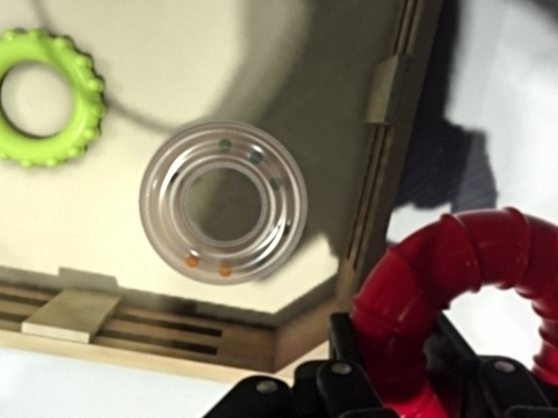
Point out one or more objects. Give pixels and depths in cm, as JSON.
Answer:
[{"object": "clear ring", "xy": [173, 169], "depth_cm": 23.1}, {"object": "light green ring", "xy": [90, 100], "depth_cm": 23.5}]

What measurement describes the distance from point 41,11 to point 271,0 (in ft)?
0.374

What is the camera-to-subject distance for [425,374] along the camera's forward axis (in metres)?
0.154

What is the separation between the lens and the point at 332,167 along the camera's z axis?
0.254m

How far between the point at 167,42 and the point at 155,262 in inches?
4.58

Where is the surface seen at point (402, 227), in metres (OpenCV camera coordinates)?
(0.069, 0.010, 0.264)

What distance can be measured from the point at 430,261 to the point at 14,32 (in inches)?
8.60

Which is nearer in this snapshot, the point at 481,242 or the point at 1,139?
the point at 481,242

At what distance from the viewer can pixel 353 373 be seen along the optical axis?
0.115 m

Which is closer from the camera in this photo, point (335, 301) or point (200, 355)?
point (200, 355)

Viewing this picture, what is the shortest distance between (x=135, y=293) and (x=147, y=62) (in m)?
0.124

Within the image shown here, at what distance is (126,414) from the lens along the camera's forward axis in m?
0.283

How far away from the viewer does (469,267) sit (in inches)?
5.45

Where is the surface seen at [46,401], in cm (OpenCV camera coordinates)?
(-13.4, 11.1, 28.1)

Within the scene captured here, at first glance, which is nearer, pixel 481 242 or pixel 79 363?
pixel 481 242

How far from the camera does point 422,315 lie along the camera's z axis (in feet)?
0.462

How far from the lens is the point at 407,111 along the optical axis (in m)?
0.201

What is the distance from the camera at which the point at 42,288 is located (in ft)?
0.868
